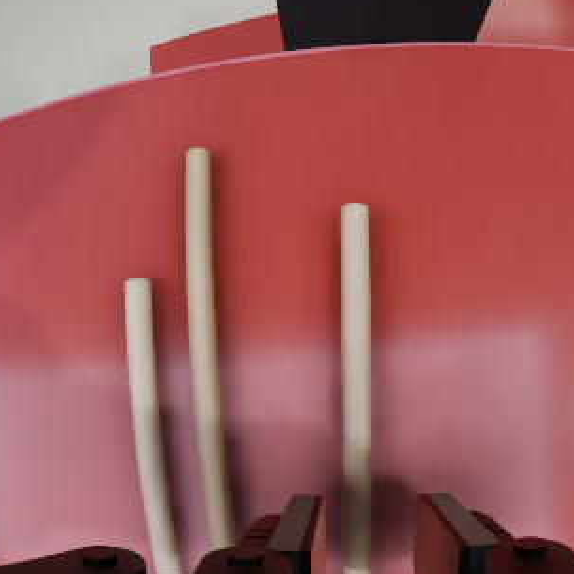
To point right at the spot at [207, 362], I need to shift 3.7 cm left and 3.9 cm up.
Measured at the fingertips, my distance to the spot at [358, 537] is 0.9 cm.
The along-axis distance from the fingertips to the spot at [207, 362] works out to 0.9 cm.
